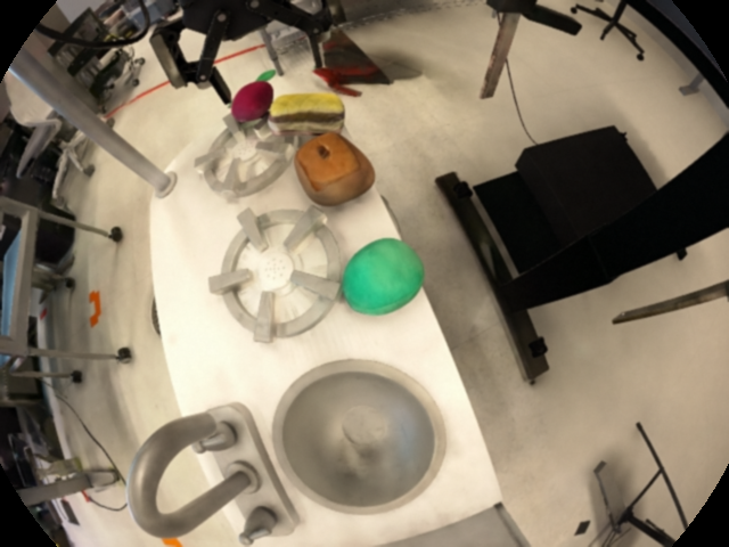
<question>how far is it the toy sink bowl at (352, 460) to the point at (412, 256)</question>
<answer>23.5 cm</answer>
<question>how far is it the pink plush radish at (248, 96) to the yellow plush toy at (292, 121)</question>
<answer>7.5 cm</answer>
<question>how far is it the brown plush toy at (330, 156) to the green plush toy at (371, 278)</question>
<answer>11.6 cm</answer>
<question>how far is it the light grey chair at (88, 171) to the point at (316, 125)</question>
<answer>171.4 cm</answer>
